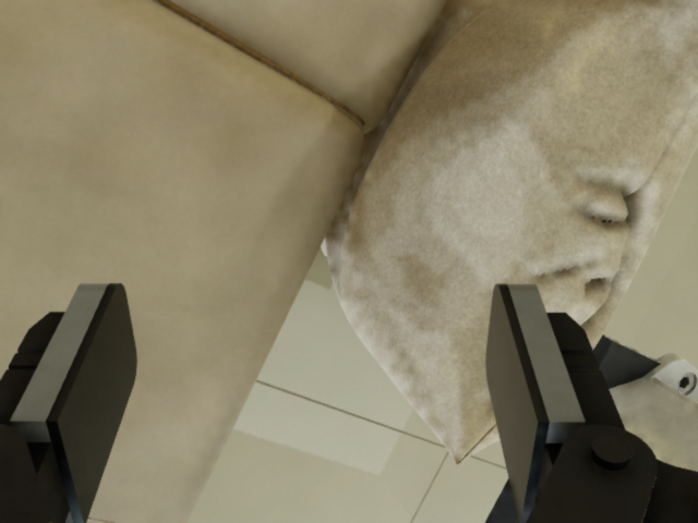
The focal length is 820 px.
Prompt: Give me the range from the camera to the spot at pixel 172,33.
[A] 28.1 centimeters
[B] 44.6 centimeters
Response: B

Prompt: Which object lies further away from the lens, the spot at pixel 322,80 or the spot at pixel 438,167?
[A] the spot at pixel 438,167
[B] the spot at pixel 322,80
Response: B

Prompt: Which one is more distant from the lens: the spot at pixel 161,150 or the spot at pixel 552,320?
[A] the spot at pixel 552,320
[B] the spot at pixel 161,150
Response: B

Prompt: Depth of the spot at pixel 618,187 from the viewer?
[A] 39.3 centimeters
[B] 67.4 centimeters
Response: A

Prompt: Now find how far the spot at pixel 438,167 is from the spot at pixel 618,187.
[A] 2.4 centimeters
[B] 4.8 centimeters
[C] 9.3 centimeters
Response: C

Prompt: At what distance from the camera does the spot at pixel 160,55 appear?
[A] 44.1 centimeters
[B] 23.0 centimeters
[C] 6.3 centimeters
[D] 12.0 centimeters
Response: A

